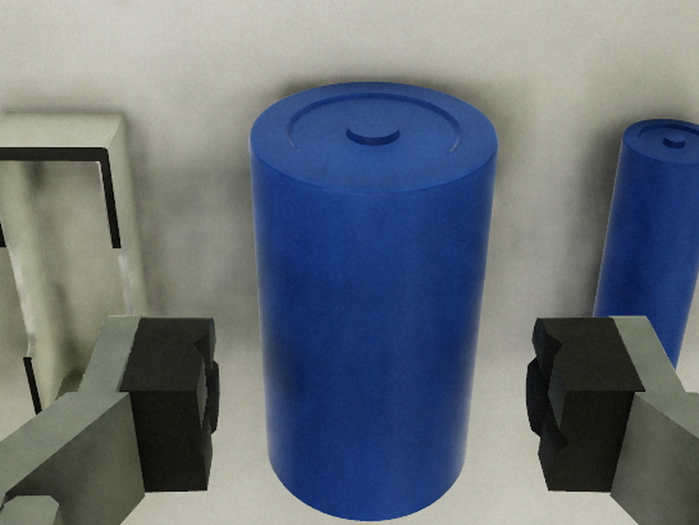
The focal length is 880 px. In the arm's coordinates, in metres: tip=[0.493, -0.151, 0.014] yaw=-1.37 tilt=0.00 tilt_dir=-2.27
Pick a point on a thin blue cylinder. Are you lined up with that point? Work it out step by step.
Thin blue cylinder: at (675, 185)
Spot straight below the gripper: (366, 257)
Offset right in the image ≈ 0.042 m
Offset up in the image ≈ 0.022 m
Image right, in the arm's axes = (cos(yaw), sin(yaw)) = (cos(-1.37), sin(-1.37)) = (0.199, -0.980)
Image up, in the arm's axes = (-sin(yaw), cos(yaw)) = (0.980, 0.199)
Move = offset right * image right + offset up * image up = 0.042 * (0.199, -0.980) + 0.022 * (0.980, 0.199) = (0.030, -0.037) m
New position = tip + move = (0.493, -0.151) + (0.030, -0.037) = (0.523, -0.188) m
Distance to move = sqrt(0.030^2 + (-0.037)^2) = 0.048 m
Lined up (within 0.02 m)? 0.048 >= 0.02, so no
